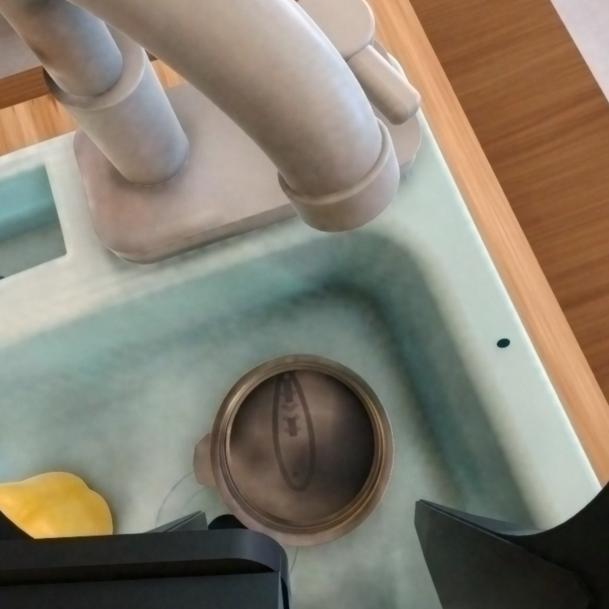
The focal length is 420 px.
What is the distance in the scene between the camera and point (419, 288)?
0.491ft

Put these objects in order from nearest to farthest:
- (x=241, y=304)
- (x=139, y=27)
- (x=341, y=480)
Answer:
(x=139, y=27)
(x=341, y=480)
(x=241, y=304)

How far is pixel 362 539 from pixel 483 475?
6.0cm

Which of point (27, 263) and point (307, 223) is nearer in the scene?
point (307, 223)

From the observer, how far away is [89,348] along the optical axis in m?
0.164

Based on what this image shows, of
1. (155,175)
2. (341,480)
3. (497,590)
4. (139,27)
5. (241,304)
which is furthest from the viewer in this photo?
(241,304)

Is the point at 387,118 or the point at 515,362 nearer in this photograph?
the point at 387,118

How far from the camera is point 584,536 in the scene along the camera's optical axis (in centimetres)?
6.3

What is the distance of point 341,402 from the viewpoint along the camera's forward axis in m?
0.159

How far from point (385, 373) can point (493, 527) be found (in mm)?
94

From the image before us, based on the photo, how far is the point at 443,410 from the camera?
163 millimetres

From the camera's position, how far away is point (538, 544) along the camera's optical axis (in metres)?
0.076

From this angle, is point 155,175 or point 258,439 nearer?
point 155,175

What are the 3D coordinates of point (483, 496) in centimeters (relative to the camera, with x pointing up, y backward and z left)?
(-7.0, -15.5, -6.5)

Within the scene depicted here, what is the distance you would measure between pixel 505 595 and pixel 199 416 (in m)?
0.132

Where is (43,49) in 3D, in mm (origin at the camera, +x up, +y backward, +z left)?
(51, -84, 52)

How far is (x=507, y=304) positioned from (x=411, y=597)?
0.125 m

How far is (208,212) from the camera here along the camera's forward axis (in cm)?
13.3

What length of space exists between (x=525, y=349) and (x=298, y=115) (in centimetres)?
11.6

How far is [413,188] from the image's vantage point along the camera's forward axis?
0.481 feet

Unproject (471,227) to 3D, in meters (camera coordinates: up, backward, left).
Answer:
(0.026, -0.144, -0.057)

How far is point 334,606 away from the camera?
0.561 ft

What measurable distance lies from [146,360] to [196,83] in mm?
151
